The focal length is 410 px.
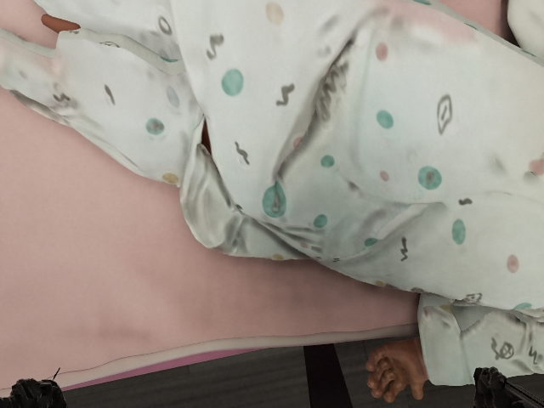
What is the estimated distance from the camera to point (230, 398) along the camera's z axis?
3.613 ft

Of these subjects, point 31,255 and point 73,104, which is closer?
point 73,104

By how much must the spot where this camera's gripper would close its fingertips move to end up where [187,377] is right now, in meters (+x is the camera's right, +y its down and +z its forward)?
(-0.226, 0.422, 1.008)

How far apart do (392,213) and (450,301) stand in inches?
3.06

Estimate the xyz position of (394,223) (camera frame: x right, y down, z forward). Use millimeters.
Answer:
(75, 12, 252)

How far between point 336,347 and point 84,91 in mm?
981

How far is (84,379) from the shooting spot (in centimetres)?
30.8

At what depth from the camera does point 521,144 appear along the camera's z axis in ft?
0.744

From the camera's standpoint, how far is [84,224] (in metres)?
0.303

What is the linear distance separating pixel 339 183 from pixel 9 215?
0.794 feet

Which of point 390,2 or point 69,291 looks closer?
point 390,2

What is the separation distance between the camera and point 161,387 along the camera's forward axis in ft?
3.627

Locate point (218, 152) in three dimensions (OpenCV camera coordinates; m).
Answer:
(-0.033, -0.032, 0.253)

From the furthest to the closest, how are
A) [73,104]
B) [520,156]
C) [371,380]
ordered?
[371,380] > [73,104] > [520,156]

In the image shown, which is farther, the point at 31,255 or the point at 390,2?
the point at 31,255

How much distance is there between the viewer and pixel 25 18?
29.4 cm

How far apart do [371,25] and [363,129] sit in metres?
0.059

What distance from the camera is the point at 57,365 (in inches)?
12.19

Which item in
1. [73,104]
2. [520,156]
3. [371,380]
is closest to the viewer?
[520,156]

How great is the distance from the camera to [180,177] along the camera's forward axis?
0.922 ft

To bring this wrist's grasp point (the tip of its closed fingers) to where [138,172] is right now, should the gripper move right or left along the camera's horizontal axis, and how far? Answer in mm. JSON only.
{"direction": "left", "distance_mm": 90}

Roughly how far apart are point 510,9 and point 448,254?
161 mm

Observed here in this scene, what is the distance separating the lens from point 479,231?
24.2cm

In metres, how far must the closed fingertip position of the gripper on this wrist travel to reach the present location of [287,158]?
0.176

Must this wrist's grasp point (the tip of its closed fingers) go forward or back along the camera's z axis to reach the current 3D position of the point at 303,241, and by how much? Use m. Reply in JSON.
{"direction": "forward", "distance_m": 0.179}

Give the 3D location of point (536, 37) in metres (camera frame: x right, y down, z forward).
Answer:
(0.163, -0.103, 0.253)

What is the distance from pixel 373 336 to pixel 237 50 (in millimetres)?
218
